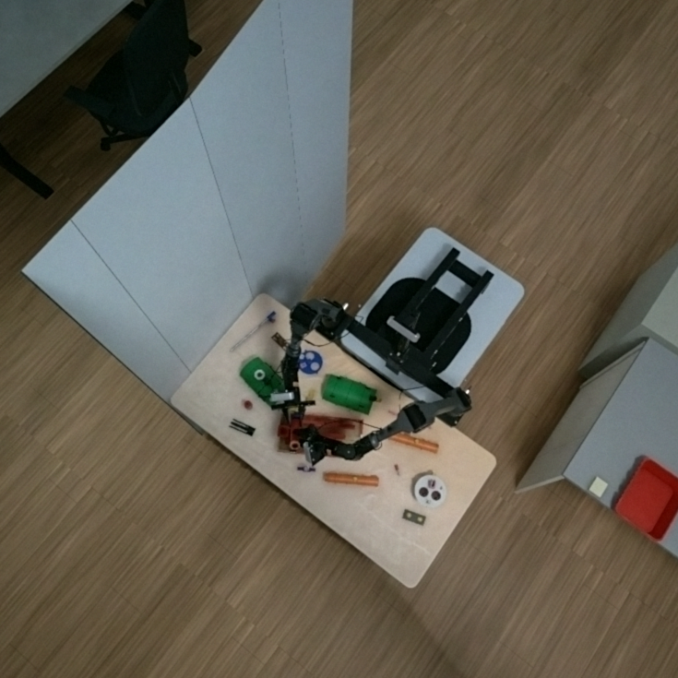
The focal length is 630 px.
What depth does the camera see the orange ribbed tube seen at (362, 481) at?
2.42 m
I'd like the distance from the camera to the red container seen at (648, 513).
2.43 m
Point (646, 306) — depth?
2.81 m
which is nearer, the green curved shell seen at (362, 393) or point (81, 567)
the green curved shell seen at (362, 393)
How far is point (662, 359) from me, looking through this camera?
2.64 m
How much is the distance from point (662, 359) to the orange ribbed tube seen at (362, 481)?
1.36 m
